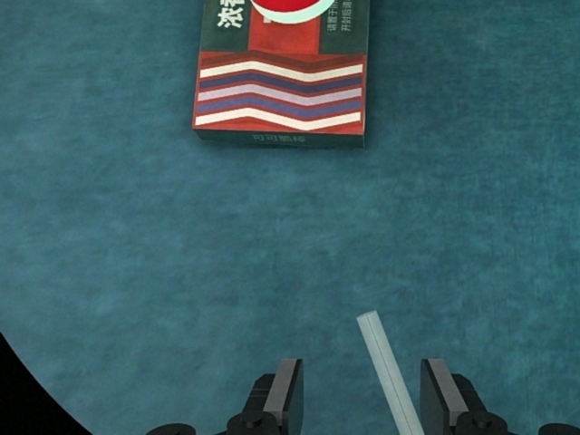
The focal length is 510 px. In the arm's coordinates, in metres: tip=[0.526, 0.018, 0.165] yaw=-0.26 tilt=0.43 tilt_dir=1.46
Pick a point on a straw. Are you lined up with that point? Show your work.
Straw: pixel (389, 372)
Where the gripper would land: (369, 385)
Gap right in the picture ≈ 0.011 m
Gap up in the picture ≈ 0.007 m
Picture right, in the arm's axes = (cos(yaw), sin(yaw)) = (cos(-0.26), sin(-0.26)) = (0.966, -0.257)
Picture up, in the arm's axes = (-sin(yaw), cos(yaw)) = (0.257, 0.966)
Move = gap right · picture right + gap up · picture up = 0.011 · (0.966, -0.257) + 0.007 · (0.257, 0.966) = (0.012, 0.004) m
Target = tip + move = (0.526, 0.018) + (0.012, 0.004) = (0.538, 0.022) m
Distance to move = √(0.012² + 0.004²) = 0.013 m
Lined up (within 0.02 m)? 0.013 < 0.02, so yes
